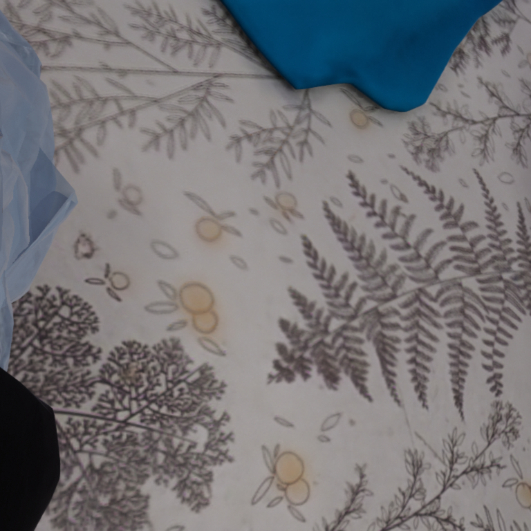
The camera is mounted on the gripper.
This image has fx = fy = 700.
Q1. whats the distance to the surface at column 390, row 214 from the gripper fingers
Measure in mm.
A1. 185

Q2. How much further along its pointing direction must the tool tip go to reach the level of the surface at column 397, row 449? Measure in mm.
A2. 128

Q3. What's the sideways correction so the jaws line up with the surface at column 397, row 449? Measure in mm. Use signs: + is right.
A3. 22

Q4. From the tips of the fingers, how far is it to the surface at column 350, row 359? Measure in mm.
A4. 149

